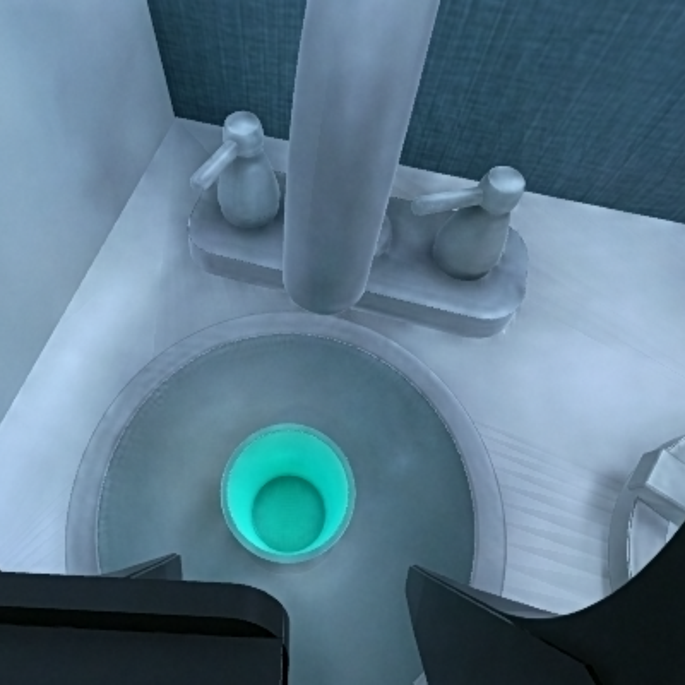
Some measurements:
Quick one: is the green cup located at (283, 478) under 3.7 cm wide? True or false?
false
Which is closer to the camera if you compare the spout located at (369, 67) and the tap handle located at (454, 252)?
the spout
